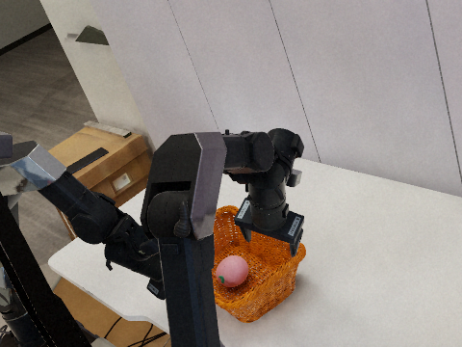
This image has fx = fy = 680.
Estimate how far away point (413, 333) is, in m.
1.107
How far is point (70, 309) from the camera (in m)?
2.824
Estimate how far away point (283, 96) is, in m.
1.622
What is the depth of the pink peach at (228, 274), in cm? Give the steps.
Real size: about 6.5 cm
Opposite edges: (220, 283), (244, 259)
Size in pixels = sqrt((244 - 220)^2 + (283 - 259)^2) = 34 px
Depth = focal length * real size / size in pixels = 680 * 6.5 / 34 = 130.0 cm
